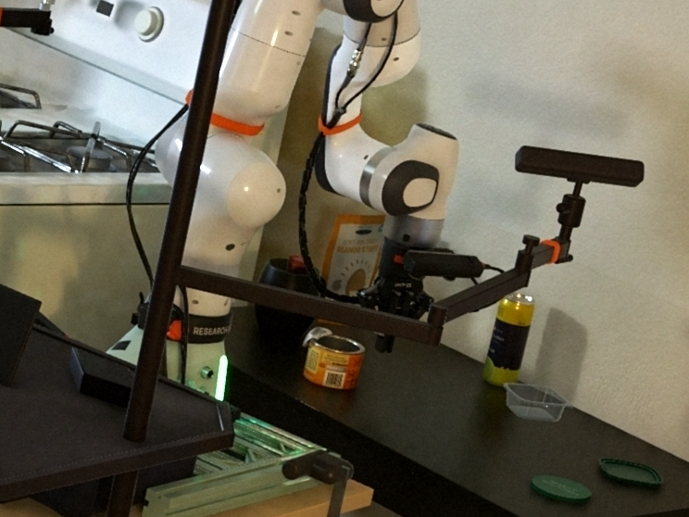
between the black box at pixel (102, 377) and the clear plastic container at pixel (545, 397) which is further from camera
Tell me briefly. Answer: My answer is the clear plastic container.
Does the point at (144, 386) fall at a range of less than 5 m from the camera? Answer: Yes
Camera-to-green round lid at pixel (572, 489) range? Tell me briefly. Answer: About 4.1 m.
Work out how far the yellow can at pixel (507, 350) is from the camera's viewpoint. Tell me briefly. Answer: About 4.5 m.
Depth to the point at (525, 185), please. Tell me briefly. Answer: Somewhere near 4.5 m.
